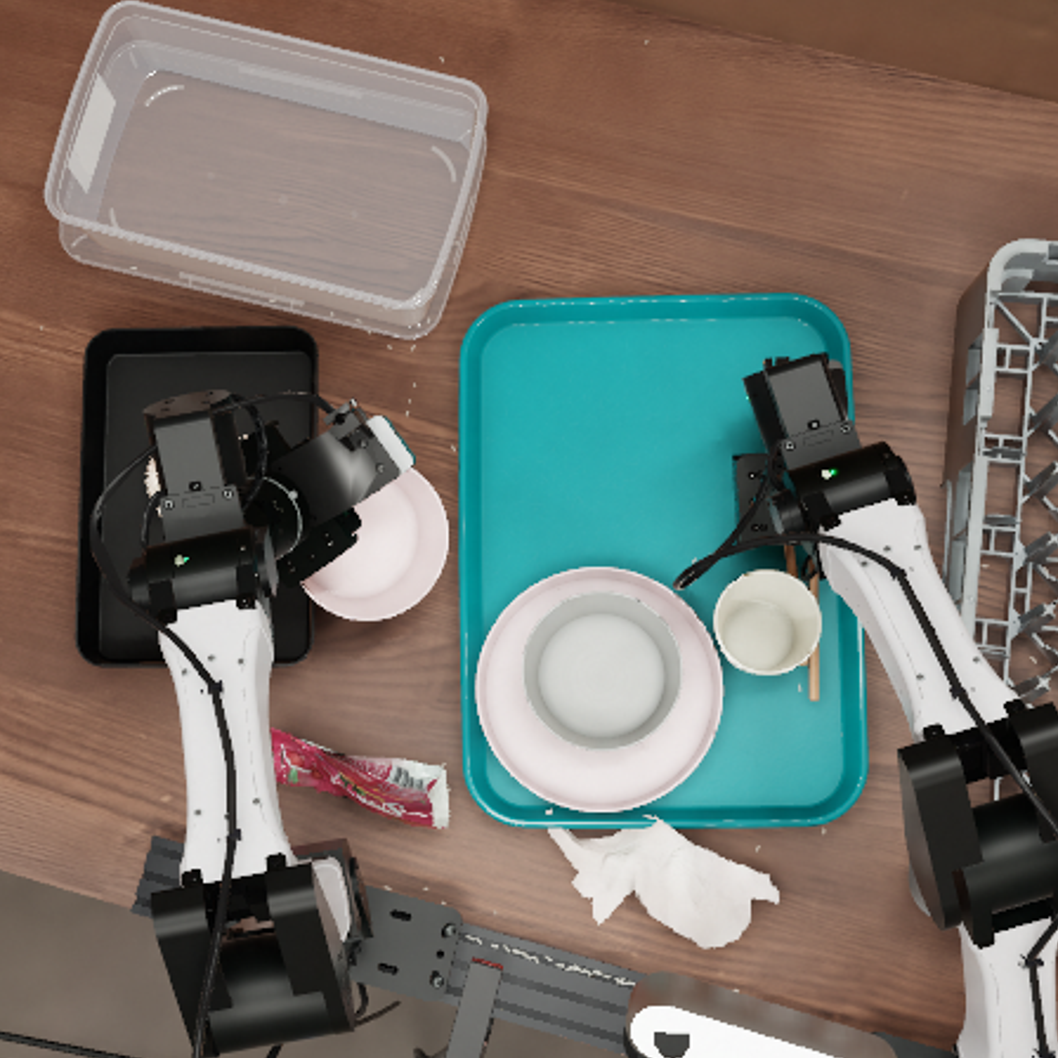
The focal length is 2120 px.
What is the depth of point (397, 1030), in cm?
232.5
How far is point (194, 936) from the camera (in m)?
1.155
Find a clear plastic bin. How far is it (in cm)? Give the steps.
Pixel: (253, 109)
Edges: (66, 110), (464, 210)
Apparent size = sqrt((464 - 66)^2 + (210 - 110)^2) = 410 px
Real size: about 32.3 cm
Distance = focal length * real size / apparent size = 2120 * 32.3 / 410 = 167.0 cm
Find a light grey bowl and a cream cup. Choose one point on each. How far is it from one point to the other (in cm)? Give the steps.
Light grey bowl: pixel (605, 660), depth: about 161.7 cm
Cream cup: pixel (754, 622), depth: about 161.4 cm
Offset in the image plane: about 11.6 cm
Depth offset = 161.7 - 161.4 = 0.3 cm
Straight-line distance = sqrt(offset in the image plane^2 + depth offset^2) = sqrt(11.6^2 + 0.3^2) = 11.6 cm
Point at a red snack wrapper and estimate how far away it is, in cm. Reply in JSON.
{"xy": [393, 787], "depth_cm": 161.4}
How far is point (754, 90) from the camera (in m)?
1.702
